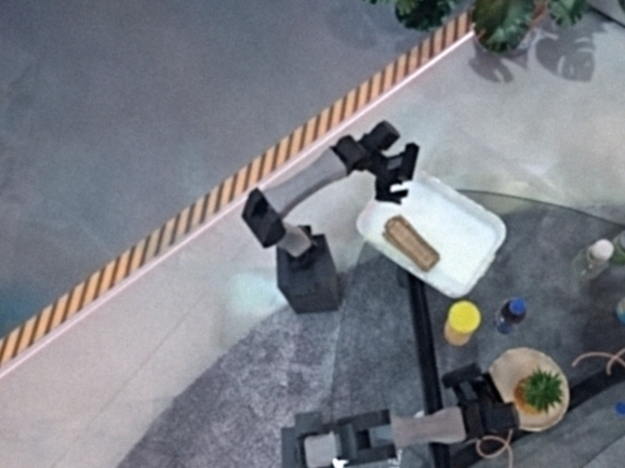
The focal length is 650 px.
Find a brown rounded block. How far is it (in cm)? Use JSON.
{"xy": [412, 242], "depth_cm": 175.4}
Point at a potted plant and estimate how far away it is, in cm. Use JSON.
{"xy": [506, 19], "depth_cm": 188.3}
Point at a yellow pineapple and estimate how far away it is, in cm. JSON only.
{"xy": [539, 393], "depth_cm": 145.1}
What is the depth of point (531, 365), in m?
1.653
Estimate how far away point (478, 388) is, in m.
1.507
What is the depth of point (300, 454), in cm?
148.5
